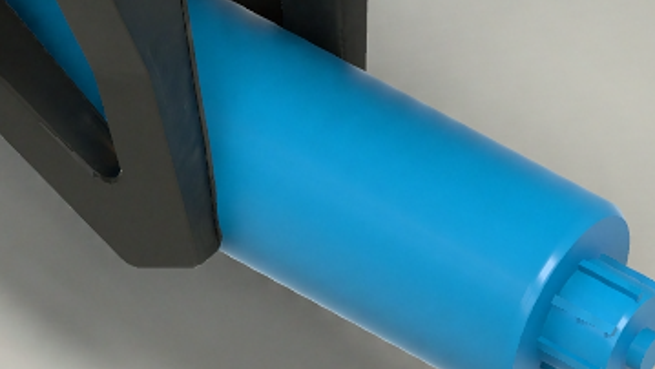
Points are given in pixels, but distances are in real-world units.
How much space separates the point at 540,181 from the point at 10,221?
0.314ft

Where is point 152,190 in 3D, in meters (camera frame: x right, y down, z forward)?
(-0.022, 0.001, 0.565)

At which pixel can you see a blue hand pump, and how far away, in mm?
[362,187], 559 mm

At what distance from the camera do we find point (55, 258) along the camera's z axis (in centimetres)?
62.1

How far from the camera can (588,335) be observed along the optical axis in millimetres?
553

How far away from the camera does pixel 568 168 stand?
0.646 metres

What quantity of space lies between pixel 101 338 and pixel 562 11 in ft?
0.300

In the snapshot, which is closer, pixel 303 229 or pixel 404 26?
pixel 303 229

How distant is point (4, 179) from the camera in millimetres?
624

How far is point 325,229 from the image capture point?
0.561 meters

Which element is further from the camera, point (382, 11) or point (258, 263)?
point (382, 11)

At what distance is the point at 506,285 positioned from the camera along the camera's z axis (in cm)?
55.0

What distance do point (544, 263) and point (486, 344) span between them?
1.3 centimetres

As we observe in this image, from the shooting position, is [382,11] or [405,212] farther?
[382,11]

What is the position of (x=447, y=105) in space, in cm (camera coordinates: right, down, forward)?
(1.8, -1.2, 64.6)

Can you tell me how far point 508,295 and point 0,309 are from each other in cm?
9.4

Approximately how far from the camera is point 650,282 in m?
0.558

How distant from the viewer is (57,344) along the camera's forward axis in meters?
0.615
